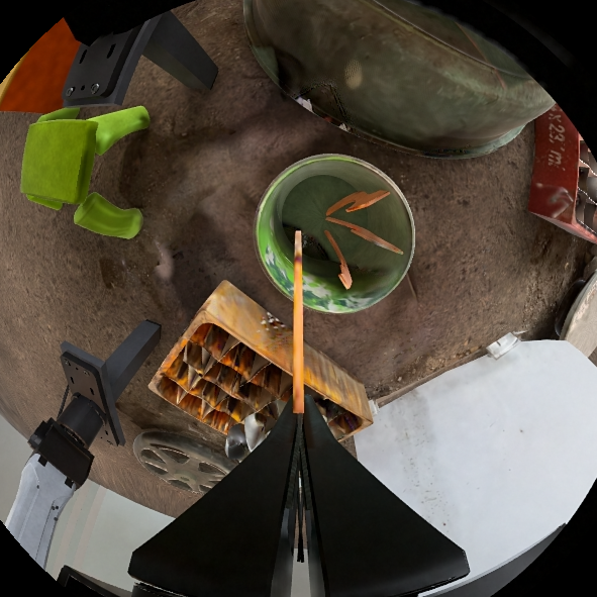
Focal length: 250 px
Operator: how far apart the yellow divided crate at (222,371) and the spoked wheel at (179,474)
Measure in millimeters. Answer in JSON.
Robot: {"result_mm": 584}
Operator: I want to know how far the spoked wheel at (179,474) is from the camera. Measure in millimeters. Answer in JSON.
Robot: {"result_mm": 656}
Operator: I'd like the distance from the camera to point (190,50). Measure in millimeters. Answer in JSON.
Robot: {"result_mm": 188}
Operator: i need the depth for the yellow divided crate at (222,371)
Measure in millimeters. Answer in JSON.
Robot: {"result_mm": 430}
Operator: Need to know if point (84,437) is further from the camera than point (335,238). Answer in JSON.
Robot: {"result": false}
